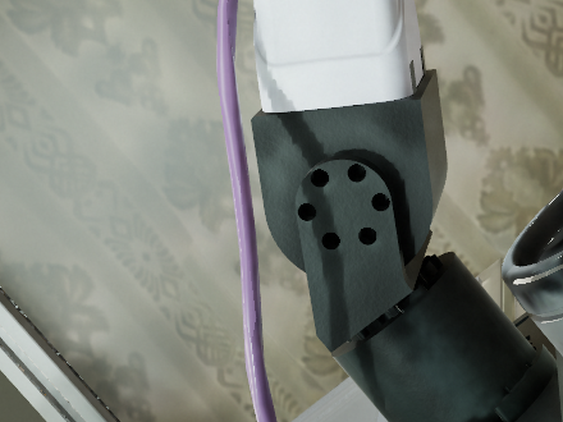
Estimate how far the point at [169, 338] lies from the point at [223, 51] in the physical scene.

Roughly 0.446 m.

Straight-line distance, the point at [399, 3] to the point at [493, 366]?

Roughly 0.140 m.

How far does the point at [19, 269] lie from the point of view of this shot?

Roughly 0.996 m.

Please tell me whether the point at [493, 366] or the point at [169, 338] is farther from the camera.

The point at [169, 338].

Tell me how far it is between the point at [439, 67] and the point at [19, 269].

Roughly 0.284 m.

